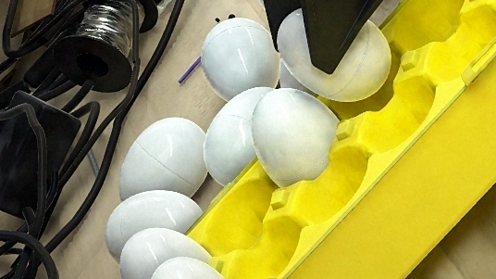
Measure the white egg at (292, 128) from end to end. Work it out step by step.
Actual span ~ 4.9 cm
Endpoints: (278, 186), (302, 90)
Apparent span = sqrt((302 - 278)**2 + (186 - 90)**2) = 99 px
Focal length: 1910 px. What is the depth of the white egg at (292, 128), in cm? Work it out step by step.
Distance from the camera = focal length * actual span / apparent span = 1910 * 4.9 / 99 = 94.5 cm
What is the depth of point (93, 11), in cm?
125.4
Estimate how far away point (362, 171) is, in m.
0.94
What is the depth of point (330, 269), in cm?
79.4
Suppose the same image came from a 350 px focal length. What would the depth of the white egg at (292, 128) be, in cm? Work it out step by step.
Distance from the camera = focal length * actual span / apparent span = 350 * 4.9 / 99 = 17.3 cm
